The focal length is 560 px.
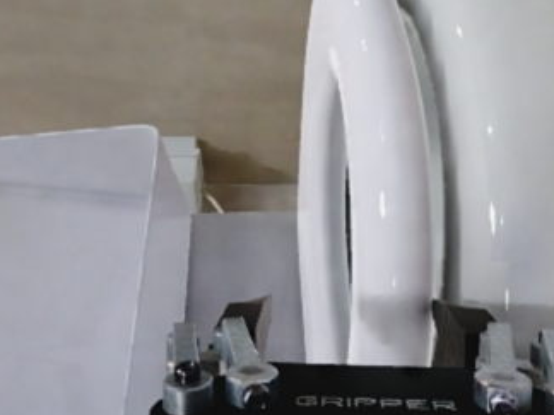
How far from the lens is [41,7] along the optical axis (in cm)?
77.6

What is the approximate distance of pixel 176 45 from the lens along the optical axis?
83.6cm

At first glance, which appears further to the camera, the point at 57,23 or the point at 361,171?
the point at 57,23

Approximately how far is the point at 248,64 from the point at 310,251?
0.436m

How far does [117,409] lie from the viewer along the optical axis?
54.6 centimetres

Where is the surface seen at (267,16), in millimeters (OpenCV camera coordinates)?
(-13, -279, 801)

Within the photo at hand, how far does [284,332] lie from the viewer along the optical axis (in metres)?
0.623

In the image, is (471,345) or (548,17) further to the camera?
(548,17)

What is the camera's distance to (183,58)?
857 millimetres

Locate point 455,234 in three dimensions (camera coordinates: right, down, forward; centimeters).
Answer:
(7.4, 1.1, 23.0)

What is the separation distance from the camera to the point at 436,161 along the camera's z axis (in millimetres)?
541

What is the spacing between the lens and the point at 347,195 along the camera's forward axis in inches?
21.86

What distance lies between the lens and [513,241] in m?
0.207

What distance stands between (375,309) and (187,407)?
12.9 cm

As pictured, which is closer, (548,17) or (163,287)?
(548,17)

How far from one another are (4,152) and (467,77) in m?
0.531

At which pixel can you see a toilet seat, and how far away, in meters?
(365, 28), 0.247 meters

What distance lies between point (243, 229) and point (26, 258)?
248mm
